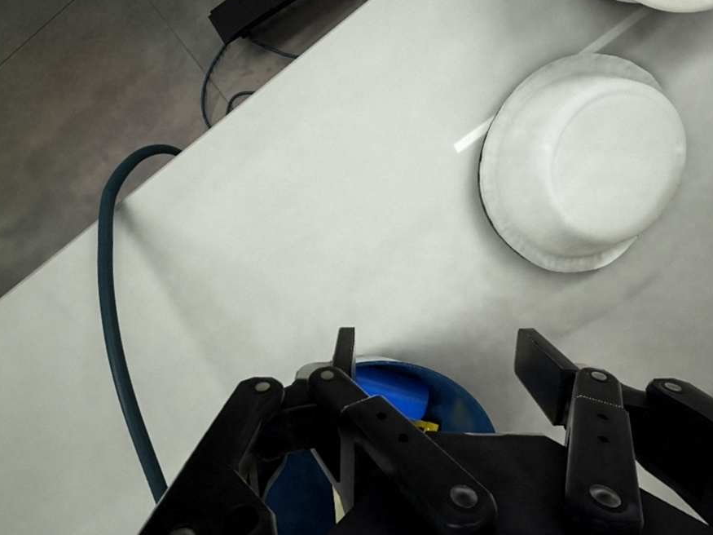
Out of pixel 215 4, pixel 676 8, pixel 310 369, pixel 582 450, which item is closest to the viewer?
pixel 582 450

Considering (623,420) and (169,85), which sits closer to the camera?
(623,420)

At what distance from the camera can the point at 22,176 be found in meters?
1.08

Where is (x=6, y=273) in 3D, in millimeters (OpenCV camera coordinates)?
(-1047, 19, 1147)

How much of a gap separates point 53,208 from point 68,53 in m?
0.42

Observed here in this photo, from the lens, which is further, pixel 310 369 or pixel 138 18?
pixel 138 18

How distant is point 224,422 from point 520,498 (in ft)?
0.23

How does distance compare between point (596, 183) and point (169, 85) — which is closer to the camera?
point (596, 183)

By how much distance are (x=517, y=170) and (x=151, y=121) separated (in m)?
1.11

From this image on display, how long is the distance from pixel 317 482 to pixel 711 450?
278 millimetres

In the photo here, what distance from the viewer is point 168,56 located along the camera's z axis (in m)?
1.02

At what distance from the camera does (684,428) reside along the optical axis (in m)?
0.10

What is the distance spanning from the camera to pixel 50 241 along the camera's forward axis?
3.701 ft

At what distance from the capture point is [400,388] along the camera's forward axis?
278mm

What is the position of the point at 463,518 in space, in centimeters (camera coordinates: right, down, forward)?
(1.8, 4.3, 6.2)

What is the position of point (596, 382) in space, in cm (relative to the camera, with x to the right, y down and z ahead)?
(7.4, 3.5, 11.0)

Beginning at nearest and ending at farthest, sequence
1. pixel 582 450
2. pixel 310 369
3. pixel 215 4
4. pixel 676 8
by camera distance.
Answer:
pixel 582 450 < pixel 310 369 < pixel 676 8 < pixel 215 4

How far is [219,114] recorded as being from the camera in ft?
3.47

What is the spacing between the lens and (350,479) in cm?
9.3

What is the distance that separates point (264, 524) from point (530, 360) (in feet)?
0.38

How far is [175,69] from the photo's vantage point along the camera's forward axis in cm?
102.9

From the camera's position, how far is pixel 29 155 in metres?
1.07

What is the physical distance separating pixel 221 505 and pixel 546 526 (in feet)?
0.20
